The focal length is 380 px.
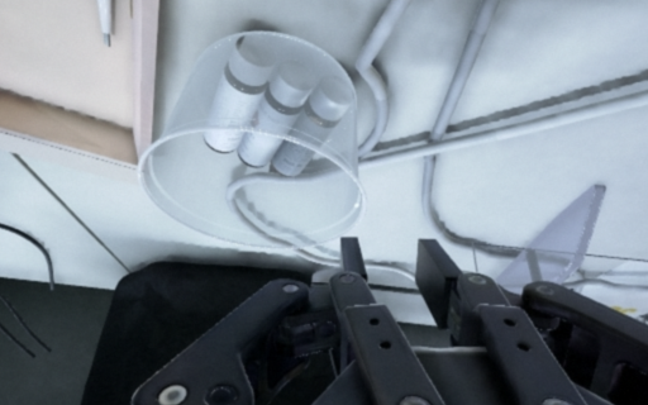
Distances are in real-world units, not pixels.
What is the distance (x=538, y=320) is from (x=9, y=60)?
295 mm

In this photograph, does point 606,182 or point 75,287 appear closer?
point 606,182

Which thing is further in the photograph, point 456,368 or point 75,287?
point 75,287

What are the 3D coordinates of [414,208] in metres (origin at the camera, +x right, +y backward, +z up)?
(0.078, -0.332, -0.005)

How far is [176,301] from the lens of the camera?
1.468 ft

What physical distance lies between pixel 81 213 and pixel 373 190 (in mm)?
304

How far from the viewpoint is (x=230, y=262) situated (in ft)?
1.573

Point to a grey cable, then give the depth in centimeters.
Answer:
[485,17], 17.1 centimeters

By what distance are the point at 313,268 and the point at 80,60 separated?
12.99 inches

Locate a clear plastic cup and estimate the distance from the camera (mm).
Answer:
(176,175), 220 mm

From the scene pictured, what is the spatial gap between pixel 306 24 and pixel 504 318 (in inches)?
6.27

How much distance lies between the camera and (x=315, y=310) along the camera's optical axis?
115 millimetres

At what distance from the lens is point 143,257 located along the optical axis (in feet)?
1.607

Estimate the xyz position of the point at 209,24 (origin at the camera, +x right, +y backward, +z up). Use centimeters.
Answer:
(-5.8, -19.4, 9.0)

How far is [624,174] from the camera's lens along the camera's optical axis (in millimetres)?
270

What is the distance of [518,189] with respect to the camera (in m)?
0.296

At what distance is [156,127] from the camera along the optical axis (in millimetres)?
266

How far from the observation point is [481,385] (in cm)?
8.2

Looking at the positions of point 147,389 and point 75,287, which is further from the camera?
point 75,287
